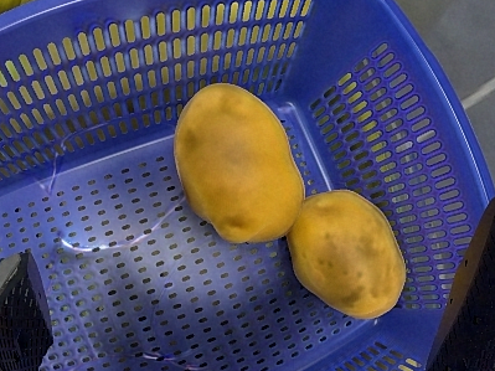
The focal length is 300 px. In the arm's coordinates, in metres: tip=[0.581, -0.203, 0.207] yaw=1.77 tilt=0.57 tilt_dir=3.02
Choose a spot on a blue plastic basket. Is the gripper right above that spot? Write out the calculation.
Blue plastic basket: at (347, 22)
Going straight down, the gripper lands at: (208, 255)
Error right in the picture ≈ 0.071 m
Error up in the picture ≈ 0.133 m
Picture right, in the arm's axes = (cos(yaw), sin(yaw)) = (cos(1.77), sin(1.77)) = (-0.198, 0.980)
Picture up, in the arm's axes = (-sin(yaw), cos(yaw)) = (-0.980, -0.198)
Move = error right × picture right + error up × picture up = 0.071 × (-0.198, 0.980) + 0.133 × (-0.980, -0.198) = (-0.144, 0.043) m
Goal = tip + move = (0.581, -0.203) + (-0.144, 0.043) = (0.437, -0.160) m
Length of the move = √((-0.144)² + 0.043²) = 0.150 m
Lined up (within 0.02 m)? 0.150 ≥ 0.02, so no
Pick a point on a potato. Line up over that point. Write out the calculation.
Potato: at (220, 159)
Going straight down, the gripper lands at: (208, 255)
Error right in the picture ≈ -0.004 m
Error up in the picture ≈ 0.043 m
Picture right, in the arm's axes = (cos(yaw), sin(yaw)) = (cos(1.77), sin(1.77)) = (-0.198, 0.980)
Picture up, in the arm's axes = (-sin(yaw), cos(yaw)) = (-0.980, -0.198)
Move = error right × picture right + error up × picture up = -0.004 × (-0.198, 0.980) + 0.043 × (-0.980, -0.198) = (-0.041, -0.012) m
Goal = tip + move = (0.581, -0.203) + (-0.041, -0.012) = (0.540, -0.215) m
Length of the move = √((-0.041)² + (-0.012)²) = 0.043 m
Lined up to begin with (within 0.02 m)? 0.043 ≥ 0.02, so no
